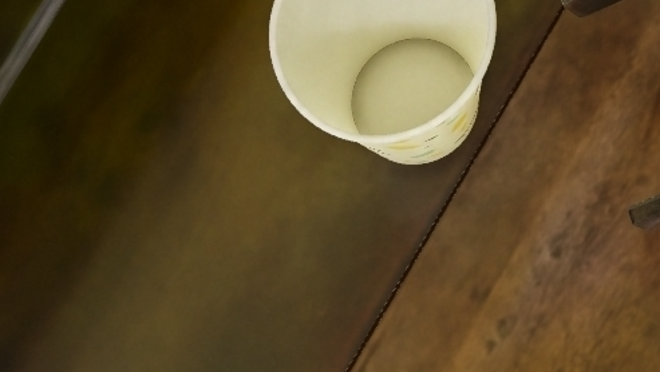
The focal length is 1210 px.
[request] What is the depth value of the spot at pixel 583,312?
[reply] 0.550 meters
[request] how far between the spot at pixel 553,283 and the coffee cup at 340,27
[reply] 0.152 meters
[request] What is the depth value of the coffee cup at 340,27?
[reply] 0.532 meters
